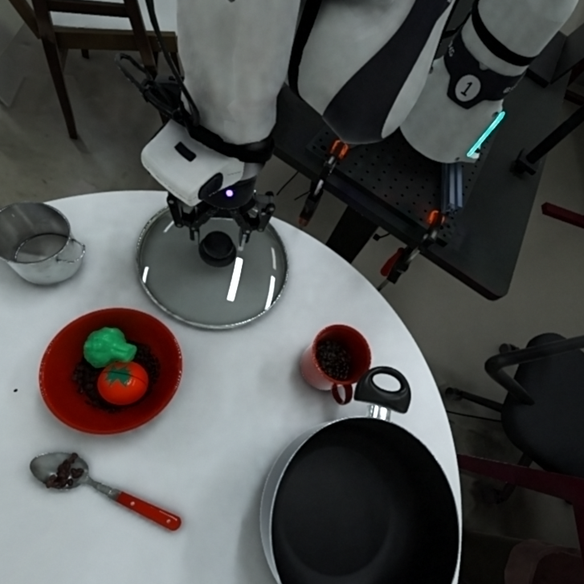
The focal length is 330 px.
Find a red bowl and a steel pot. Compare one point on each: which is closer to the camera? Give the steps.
Red bowl: at (72, 414), depth ≈ 40.3 cm
Steel pot: at (26, 248), depth ≈ 49.0 cm
Comparison: 40.3 < 49.0
Answer: red bowl
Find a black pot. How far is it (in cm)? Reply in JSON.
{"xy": [397, 519], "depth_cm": 49.7}
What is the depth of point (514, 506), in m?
1.391
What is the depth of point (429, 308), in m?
1.609
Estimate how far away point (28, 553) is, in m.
0.384
